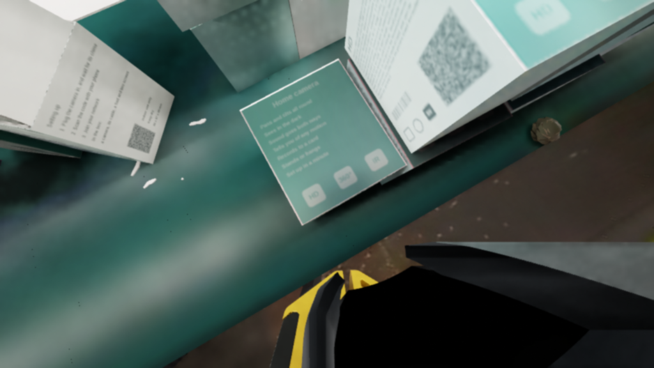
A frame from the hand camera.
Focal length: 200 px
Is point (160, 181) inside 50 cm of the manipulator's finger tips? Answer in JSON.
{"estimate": true}
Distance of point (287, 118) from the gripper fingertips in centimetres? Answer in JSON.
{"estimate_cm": 11}
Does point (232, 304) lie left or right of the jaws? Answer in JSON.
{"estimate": "left"}
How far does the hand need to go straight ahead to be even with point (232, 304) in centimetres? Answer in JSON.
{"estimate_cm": 4}
